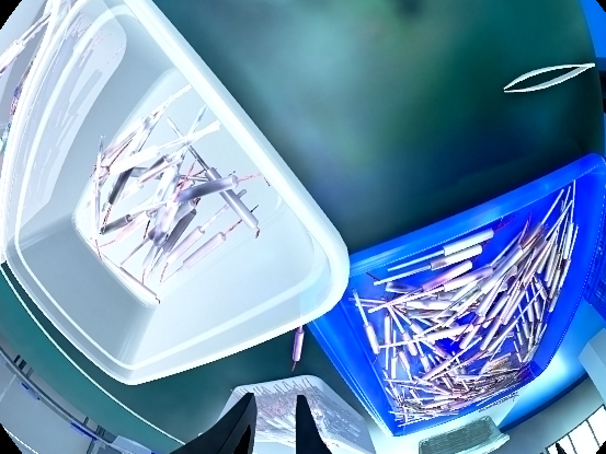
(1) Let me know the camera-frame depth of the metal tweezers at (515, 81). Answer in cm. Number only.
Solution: 8.5
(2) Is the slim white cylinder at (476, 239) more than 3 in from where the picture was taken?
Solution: Yep.
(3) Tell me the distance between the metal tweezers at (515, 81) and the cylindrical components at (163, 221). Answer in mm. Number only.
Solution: 200
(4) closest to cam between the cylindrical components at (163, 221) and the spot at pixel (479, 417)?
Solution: cylindrical components at (163, 221)
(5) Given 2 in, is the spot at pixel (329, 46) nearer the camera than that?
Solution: Nope.
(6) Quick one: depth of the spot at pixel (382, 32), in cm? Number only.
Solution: 9.0
